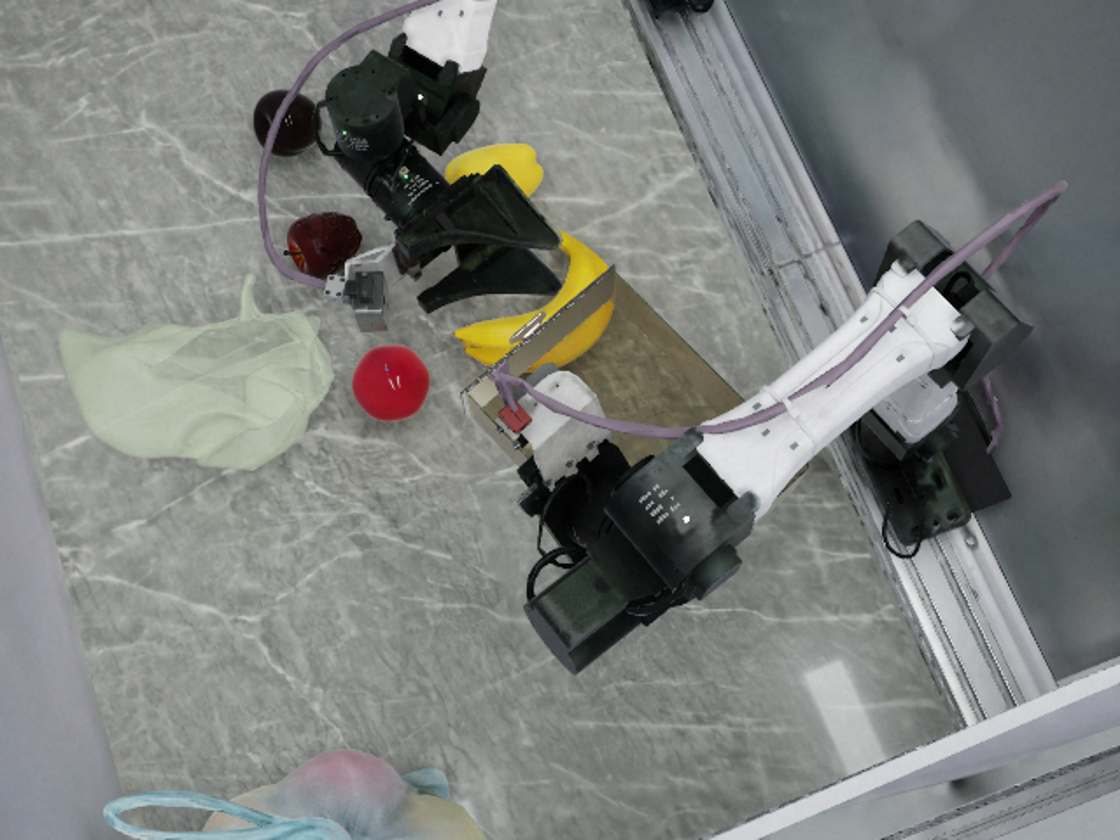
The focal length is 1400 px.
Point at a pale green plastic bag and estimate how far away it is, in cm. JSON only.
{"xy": [139, 408], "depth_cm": 119.4}
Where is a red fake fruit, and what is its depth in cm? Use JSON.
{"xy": [399, 396], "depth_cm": 127.4}
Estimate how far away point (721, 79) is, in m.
1.456
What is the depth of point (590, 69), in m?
1.462
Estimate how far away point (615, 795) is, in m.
1.214
